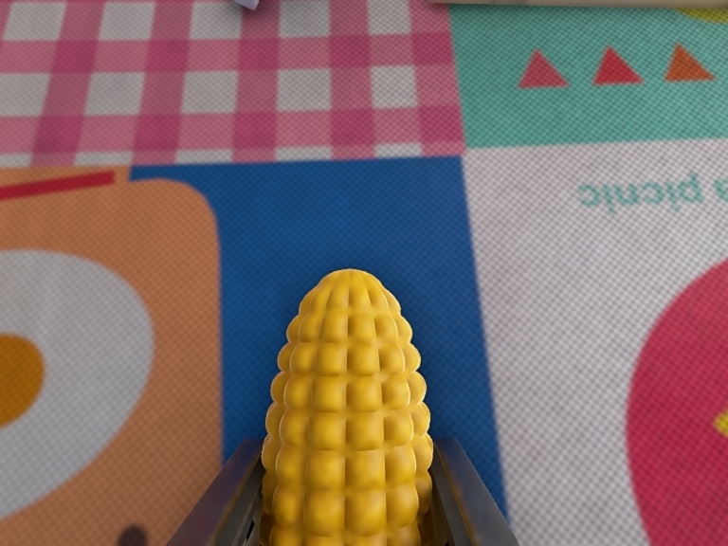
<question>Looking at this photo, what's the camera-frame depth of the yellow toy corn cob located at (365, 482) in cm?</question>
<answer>4.6 cm</answer>
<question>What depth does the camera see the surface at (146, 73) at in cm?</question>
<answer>11.5 cm</answer>
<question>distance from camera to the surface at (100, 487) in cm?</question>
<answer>8.3 cm</answer>
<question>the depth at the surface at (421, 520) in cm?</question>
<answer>5.0 cm</answer>
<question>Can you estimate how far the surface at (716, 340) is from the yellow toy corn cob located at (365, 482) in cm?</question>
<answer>10.0 cm</answer>
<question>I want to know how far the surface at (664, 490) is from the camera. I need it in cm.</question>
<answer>8.2 cm</answer>
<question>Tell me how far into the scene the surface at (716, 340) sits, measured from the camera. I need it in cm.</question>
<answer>9.1 cm</answer>
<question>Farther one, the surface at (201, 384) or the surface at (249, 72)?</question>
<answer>the surface at (249, 72)</answer>
